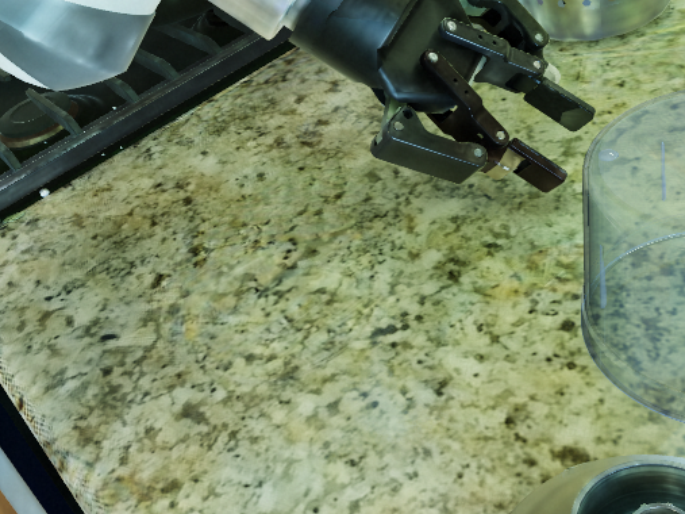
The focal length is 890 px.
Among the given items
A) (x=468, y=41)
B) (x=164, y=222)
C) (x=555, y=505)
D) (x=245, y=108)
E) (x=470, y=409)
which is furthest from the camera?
(x=245, y=108)

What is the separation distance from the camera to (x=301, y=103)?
2.376 ft

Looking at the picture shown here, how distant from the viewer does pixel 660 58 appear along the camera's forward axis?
2.130 feet

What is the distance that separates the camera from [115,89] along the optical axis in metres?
0.773

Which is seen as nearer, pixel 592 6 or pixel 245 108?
pixel 592 6

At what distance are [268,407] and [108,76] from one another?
0.195m

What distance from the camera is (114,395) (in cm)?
51.7

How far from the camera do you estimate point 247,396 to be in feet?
1.616

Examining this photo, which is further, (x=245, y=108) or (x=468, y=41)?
(x=245, y=108)

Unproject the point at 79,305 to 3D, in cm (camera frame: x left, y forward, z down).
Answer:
(17.8, 58.9, 3.2)

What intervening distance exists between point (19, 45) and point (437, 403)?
10.46 inches

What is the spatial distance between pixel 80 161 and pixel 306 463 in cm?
38.3

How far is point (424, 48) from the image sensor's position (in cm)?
49.6

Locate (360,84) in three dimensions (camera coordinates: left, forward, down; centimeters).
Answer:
(-1.4, 72.5, -14.3)

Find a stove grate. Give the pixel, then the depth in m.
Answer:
[87, 146], 0.721 m

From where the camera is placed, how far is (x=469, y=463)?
1.412 feet

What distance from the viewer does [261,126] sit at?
71.1 cm

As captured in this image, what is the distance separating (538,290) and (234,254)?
0.201m
